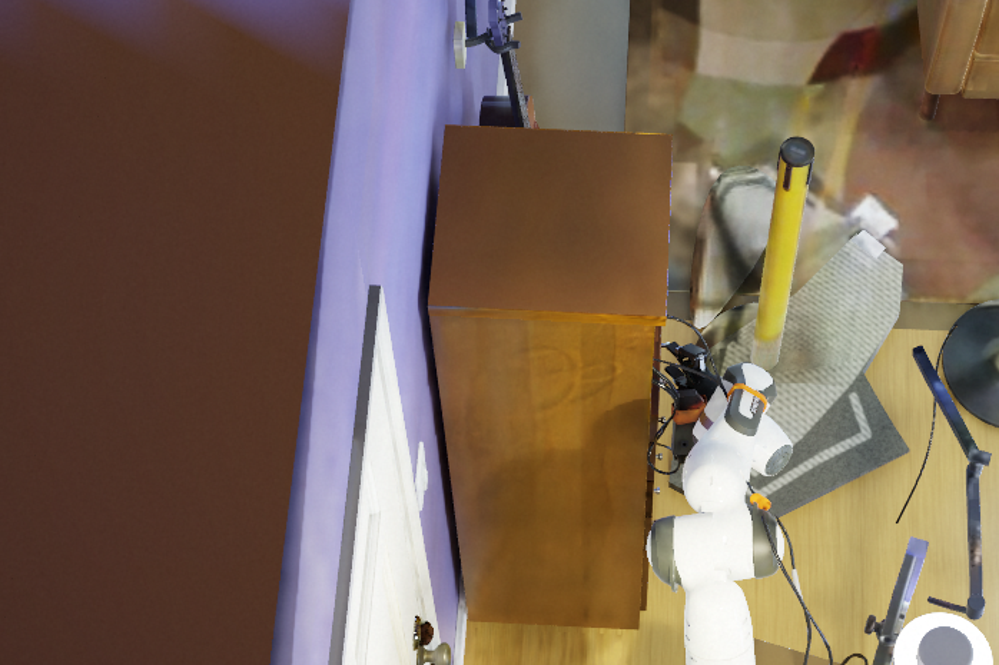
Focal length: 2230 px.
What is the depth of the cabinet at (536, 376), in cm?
398.3
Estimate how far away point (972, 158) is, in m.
5.658
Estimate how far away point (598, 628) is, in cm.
504.7
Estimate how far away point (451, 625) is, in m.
4.853
